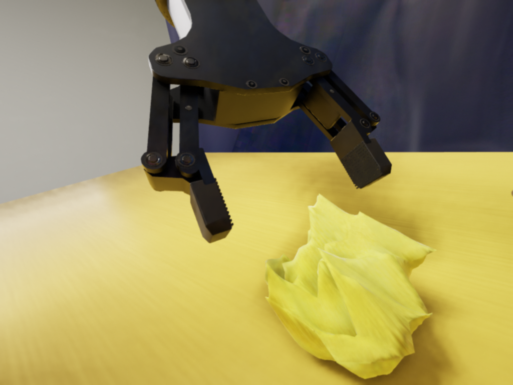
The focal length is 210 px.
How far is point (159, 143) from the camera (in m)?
0.07
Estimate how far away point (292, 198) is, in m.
0.22
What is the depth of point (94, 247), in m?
0.18
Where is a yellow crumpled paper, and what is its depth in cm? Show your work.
Position in the image: (328, 314)
Endpoints: (315, 356), (382, 223)
Span in pixels = √((382 - 315)² + (356 - 223)²) = 149 px
Real span ≈ 5.2 cm
Depth = focal length × real span / span in pixels = 210 × 5.2 / 149 = 7.3 cm
